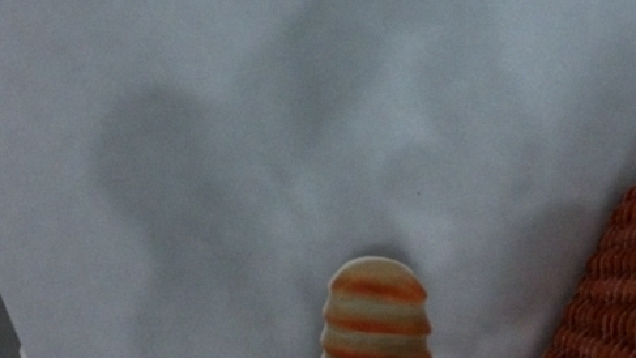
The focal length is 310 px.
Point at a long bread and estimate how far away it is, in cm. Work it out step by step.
Location: (368, 318)
Edges: (321, 334), (430, 334)
Apparent span = 430 - 321 = 109 px
Actual span ≈ 6.0 cm
Depth = focal length × actual span / apparent span = 310 × 6.0 / 109 = 17.1 cm
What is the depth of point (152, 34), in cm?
23.9
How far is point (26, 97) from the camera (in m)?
0.24
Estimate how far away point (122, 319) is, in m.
0.23
